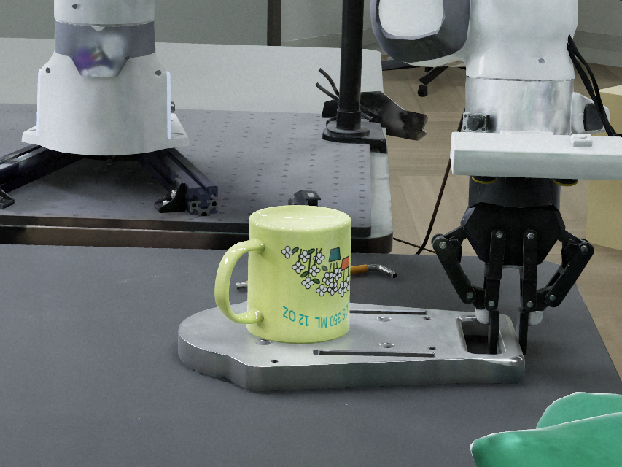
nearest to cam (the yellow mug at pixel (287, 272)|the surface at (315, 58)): the yellow mug at pixel (287, 272)
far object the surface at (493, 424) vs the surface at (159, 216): the surface at (159, 216)
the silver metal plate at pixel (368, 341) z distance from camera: 1.4 m
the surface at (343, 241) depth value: 1.4 m
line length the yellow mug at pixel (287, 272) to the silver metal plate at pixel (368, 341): 0.1 m
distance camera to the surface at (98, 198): 1.9 m
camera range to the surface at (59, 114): 1.9 m
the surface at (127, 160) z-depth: 2.1 m
